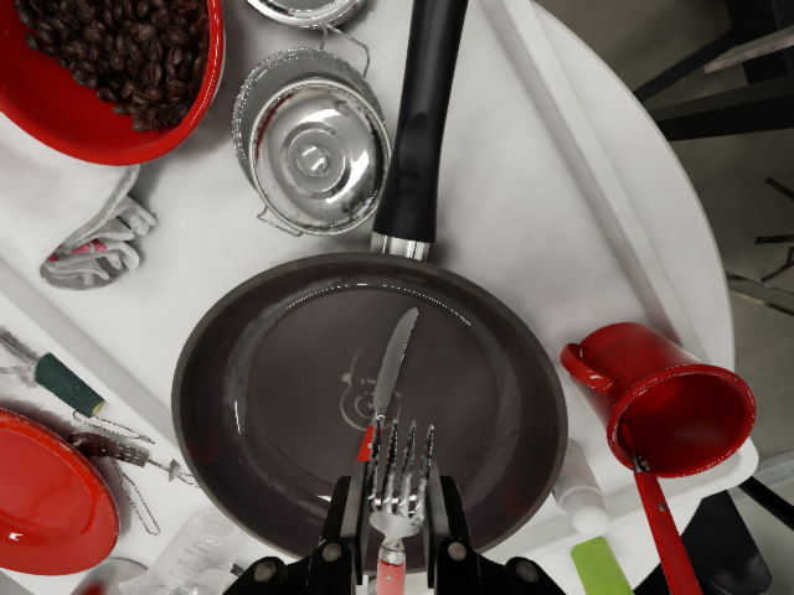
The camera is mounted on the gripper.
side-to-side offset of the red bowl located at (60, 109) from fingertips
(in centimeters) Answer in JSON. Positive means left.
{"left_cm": 22.0}
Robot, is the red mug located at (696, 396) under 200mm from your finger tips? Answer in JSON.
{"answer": false}
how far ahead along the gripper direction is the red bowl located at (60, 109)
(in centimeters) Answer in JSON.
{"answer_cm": 12.4}
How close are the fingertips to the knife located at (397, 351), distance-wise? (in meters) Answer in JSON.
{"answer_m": 0.155}
